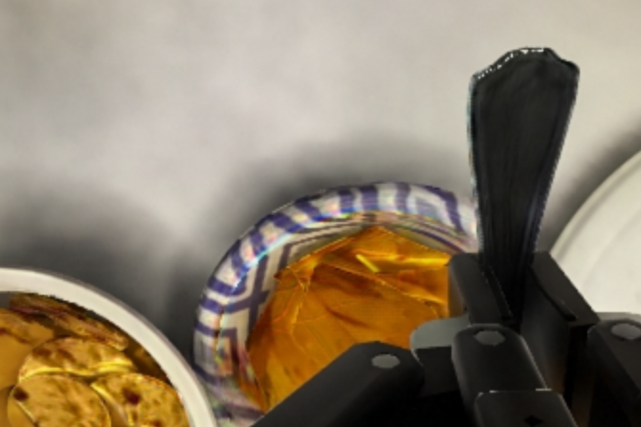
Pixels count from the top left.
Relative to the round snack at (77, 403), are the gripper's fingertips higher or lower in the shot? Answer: higher
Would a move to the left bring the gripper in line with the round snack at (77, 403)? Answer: yes
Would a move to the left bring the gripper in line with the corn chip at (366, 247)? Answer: yes
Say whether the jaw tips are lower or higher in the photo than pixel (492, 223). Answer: lower
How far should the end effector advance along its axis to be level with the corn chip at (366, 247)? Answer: 119 mm
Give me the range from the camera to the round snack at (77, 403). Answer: 297 mm
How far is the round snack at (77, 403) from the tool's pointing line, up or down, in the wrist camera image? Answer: down 99 mm
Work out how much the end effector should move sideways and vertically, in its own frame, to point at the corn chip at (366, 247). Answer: left 22 mm / down 39 mm
